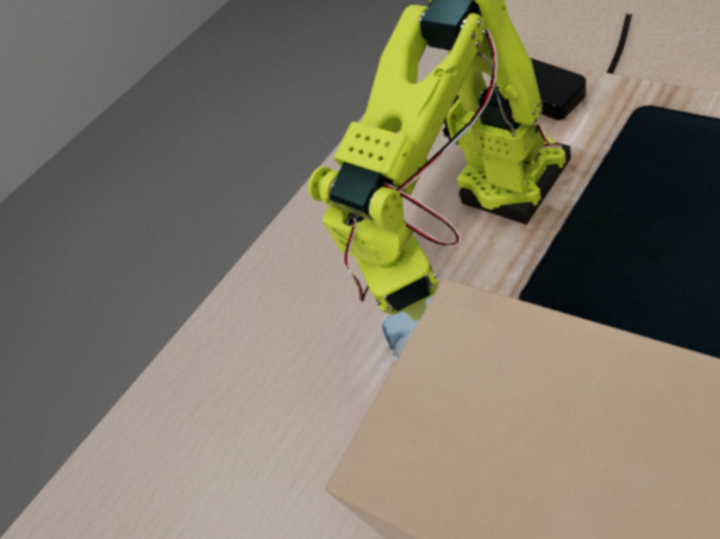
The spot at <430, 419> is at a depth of 337 millimeters.
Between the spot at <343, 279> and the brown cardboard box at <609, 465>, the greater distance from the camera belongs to the spot at <343, 279>.
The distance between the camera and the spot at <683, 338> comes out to 466 millimeters.
